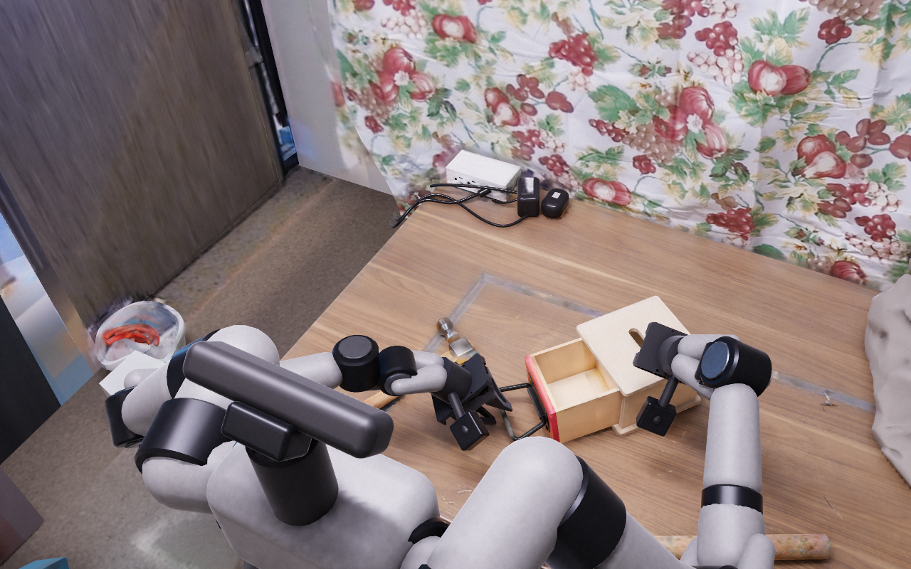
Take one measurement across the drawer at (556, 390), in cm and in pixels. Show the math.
Actual size ~ 14.2 cm
Endpoints: (542, 350), (573, 438)
Size in pixels = sqrt((573 - 542)**2 + (438 - 350)**2) = 93 px
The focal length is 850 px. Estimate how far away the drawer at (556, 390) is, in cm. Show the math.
Distance = focal length * actual size / size in pixels = 850 * 14.2 / 93 = 129.8 cm
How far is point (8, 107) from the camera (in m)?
2.157
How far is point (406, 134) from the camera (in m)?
1.776
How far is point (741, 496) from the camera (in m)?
0.893
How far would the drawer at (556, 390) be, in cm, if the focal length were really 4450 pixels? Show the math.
Distance = focal length * actual size / size in pixels = 4450 * 14.2 / 93 = 679.5 cm
